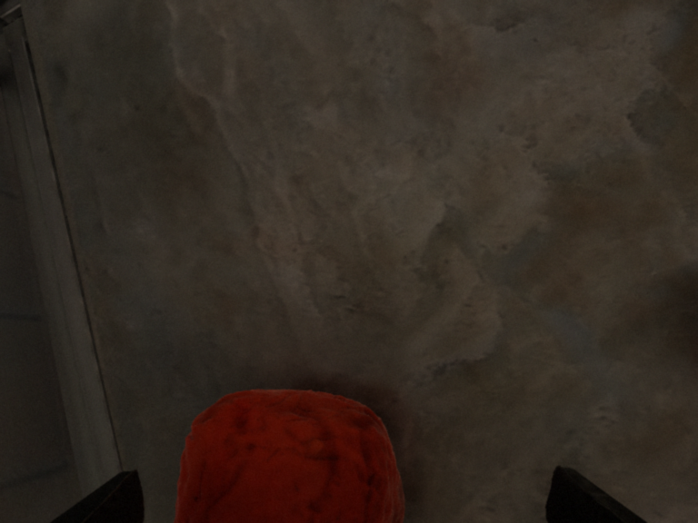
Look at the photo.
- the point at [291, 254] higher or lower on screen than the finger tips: Higher
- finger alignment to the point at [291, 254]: Left by 0.02 m, then up by 0.03 m
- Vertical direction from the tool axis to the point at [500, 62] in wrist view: Up
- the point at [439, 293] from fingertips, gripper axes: Right by 0.03 m, then up by 0.02 m, then forward by 0.07 m
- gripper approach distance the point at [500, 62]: 0.11 m
